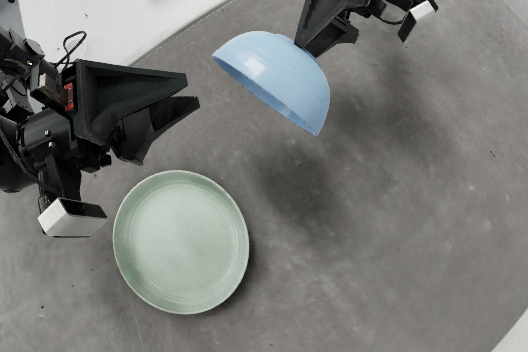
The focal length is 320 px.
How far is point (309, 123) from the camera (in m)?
0.28
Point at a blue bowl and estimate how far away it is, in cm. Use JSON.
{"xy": [278, 54], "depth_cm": 26.5}
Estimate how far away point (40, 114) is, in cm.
20.2
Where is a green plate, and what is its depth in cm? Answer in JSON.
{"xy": [207, 253], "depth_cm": 40.5}
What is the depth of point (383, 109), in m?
0.49
